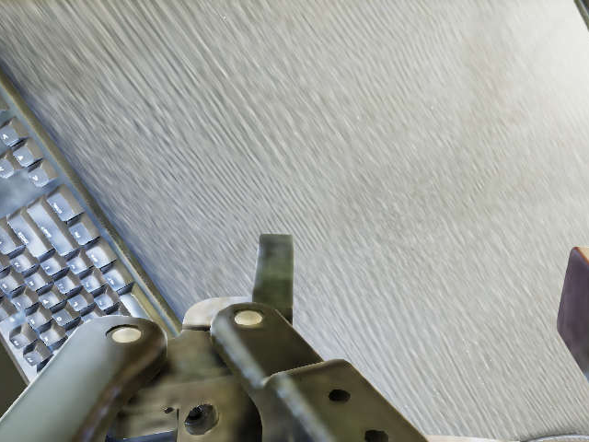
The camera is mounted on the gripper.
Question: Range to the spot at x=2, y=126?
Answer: approximately 0.571 m

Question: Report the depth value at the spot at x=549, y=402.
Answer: approximately 0.677 m

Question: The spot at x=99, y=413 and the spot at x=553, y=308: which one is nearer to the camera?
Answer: the spot at x=99, y=413

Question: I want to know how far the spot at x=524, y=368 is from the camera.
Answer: approximately 0.664 m

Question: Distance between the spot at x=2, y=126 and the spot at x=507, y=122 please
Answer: approximately 0.386 m

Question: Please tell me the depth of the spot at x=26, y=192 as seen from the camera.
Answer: approximately 0.599 m

